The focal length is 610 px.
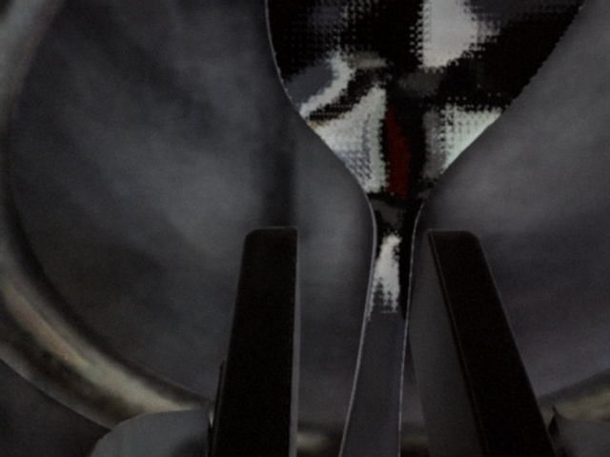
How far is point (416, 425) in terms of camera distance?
13.5cm

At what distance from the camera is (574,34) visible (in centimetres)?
7.0

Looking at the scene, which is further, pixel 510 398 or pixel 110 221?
pixel 110 221

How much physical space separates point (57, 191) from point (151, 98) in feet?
0.07

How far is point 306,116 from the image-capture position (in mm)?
71

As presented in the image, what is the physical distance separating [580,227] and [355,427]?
0.05 metres

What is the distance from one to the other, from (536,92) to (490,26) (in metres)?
0.01

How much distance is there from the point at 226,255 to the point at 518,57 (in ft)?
0.17

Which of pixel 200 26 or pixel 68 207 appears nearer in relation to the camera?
pixel 200 26

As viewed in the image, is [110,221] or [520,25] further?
[110,221]

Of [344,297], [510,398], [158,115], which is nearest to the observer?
[510,398]

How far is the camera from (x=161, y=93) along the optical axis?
0.08 meters

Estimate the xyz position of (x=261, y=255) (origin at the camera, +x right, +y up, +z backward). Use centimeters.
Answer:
(-0.5, -0.3, -7.3)

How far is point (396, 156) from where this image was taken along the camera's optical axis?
3.03 inches

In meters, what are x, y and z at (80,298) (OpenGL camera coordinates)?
(-0.039, -0.012, -0.105)

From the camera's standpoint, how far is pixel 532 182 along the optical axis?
3.34 inches

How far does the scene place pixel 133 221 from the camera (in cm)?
9.1

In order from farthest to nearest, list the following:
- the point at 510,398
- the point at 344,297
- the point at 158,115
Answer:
the point at 344,297
the point at 158,115
the point at 510,398

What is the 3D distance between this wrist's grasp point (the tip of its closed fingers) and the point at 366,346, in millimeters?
15

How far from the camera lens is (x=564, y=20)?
61mm

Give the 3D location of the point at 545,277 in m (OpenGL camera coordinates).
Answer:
(0.039, -0.008, -0.099)

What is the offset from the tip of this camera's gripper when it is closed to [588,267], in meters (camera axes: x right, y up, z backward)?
(0.038, 0.001, -0.012)

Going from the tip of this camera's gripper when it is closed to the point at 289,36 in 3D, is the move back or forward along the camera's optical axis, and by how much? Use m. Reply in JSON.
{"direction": "back", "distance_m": 0.023}

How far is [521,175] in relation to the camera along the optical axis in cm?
8.4

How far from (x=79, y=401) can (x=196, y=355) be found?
0.02 meters

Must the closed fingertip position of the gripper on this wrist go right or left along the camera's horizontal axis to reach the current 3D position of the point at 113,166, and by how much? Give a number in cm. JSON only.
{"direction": "left", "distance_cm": 3.3}

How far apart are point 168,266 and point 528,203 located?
0.06 metres
